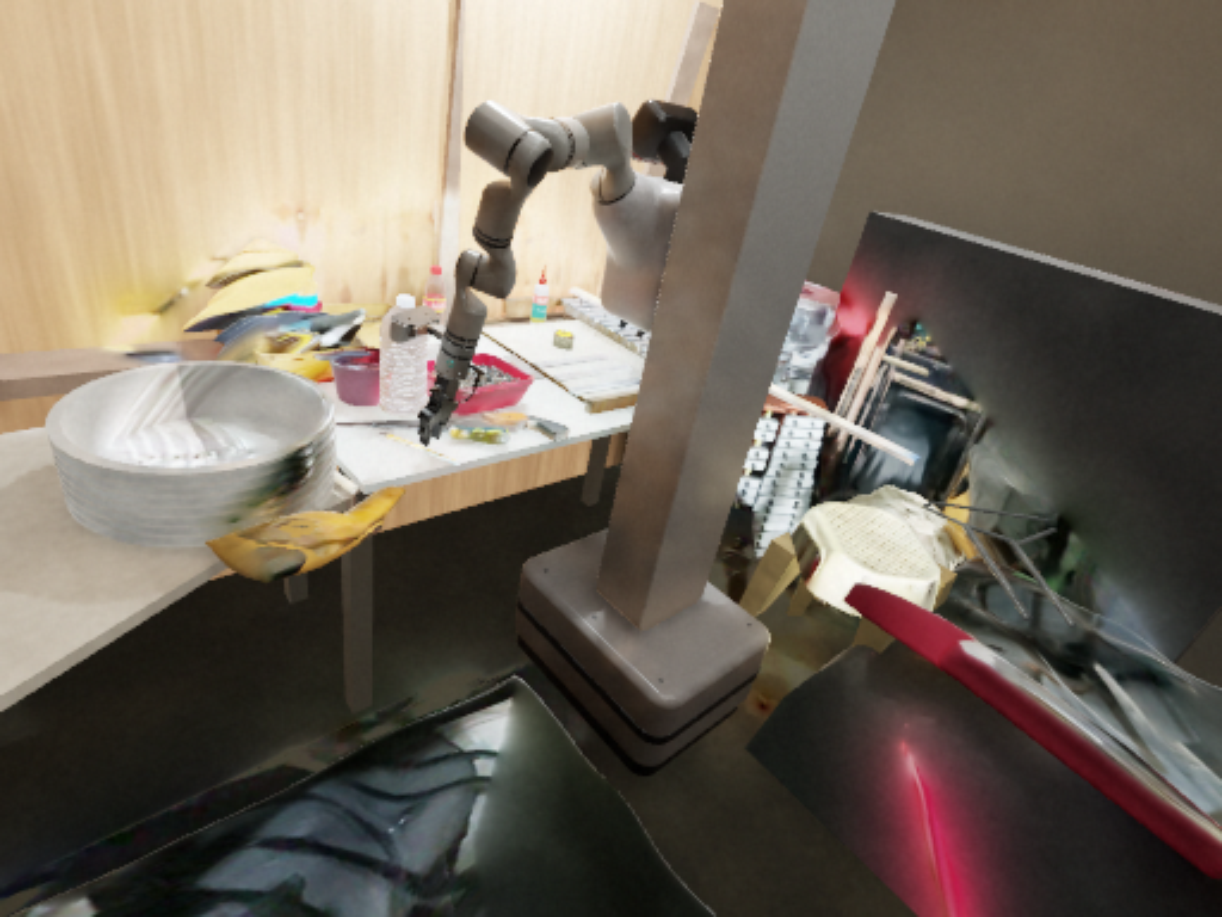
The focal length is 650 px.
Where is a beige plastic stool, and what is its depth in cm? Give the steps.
Location: (850, 540)
Edge pixels: (766, 548), (944, 600)
Size in pixels = √((944 − 766)² + (600 − 548)²) = 185 px
True size ≈ 45.9 cm
Depth = focal length × true size ÷ size in pixels = 650 × 45.9 ÷ 185 = 161.3 cm
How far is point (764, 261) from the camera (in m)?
1.09
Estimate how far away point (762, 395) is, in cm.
129.8
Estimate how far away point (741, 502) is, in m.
2.27
